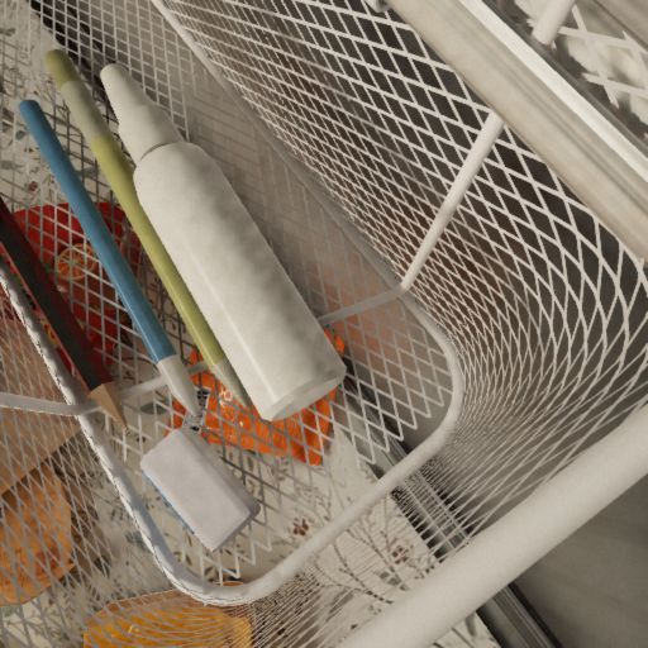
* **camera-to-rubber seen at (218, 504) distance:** 12.3 cm
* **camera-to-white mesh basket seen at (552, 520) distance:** 3.2 cm
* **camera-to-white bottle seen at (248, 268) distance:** 13.0 cm
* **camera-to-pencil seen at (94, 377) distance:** 13.9 cm
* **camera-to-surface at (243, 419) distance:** 45.6 cm
